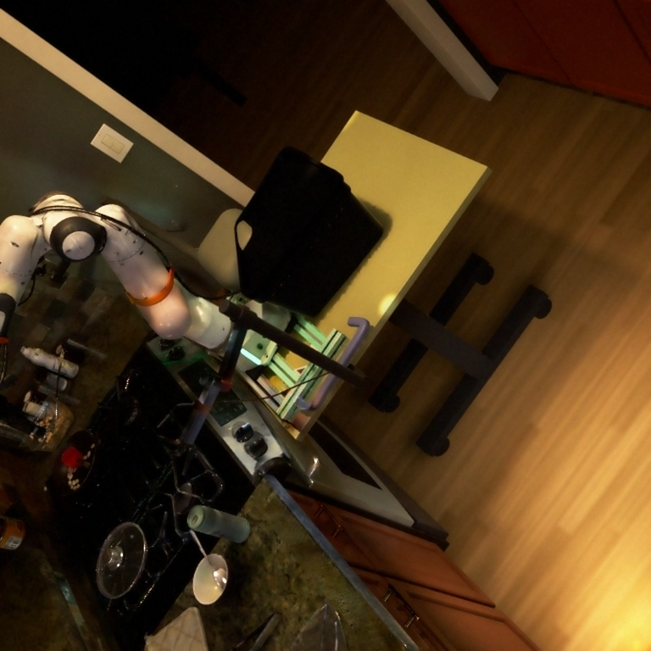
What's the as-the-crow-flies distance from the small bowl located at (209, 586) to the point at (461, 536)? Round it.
~3 feet
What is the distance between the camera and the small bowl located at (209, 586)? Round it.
~6 feet
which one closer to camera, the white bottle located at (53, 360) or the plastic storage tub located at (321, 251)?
the plastic storage tub
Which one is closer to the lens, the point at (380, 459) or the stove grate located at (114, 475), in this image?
the stove grate located at (114, 475)
